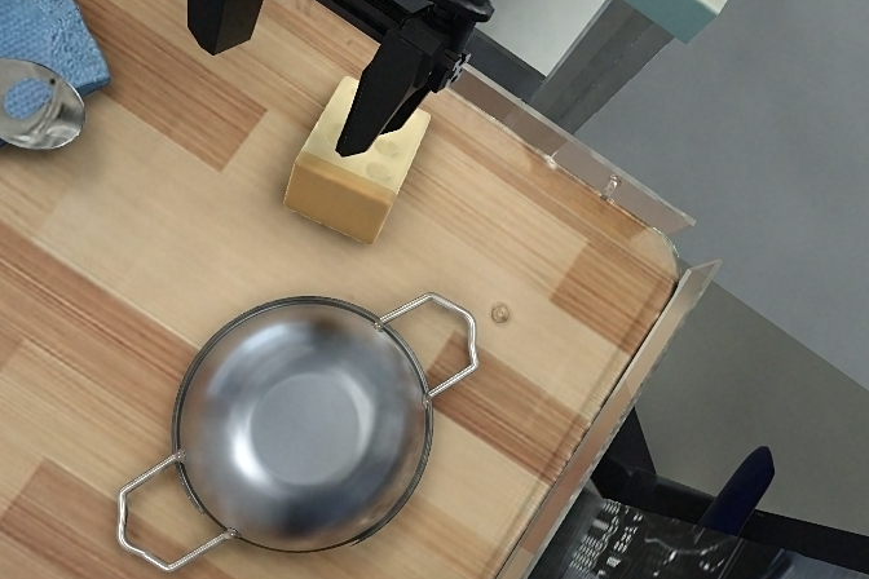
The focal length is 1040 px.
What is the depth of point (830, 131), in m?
1.006
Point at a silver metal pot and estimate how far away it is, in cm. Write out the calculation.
Location: (255, 440)
Endpoints: (187, 369), (411, 494)
Apparent size = √((411 − 187)² + (494 − 369)²) = 257 px
Real size ≈ 9.3 cm
Distance from the camera = focal length × real size / apparent size = 1040 × 9.3 / 257 = 37.6 cm
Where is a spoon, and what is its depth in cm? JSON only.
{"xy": [34, 131], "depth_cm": 36.8}
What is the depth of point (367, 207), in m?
0.366
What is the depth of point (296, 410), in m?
0.351
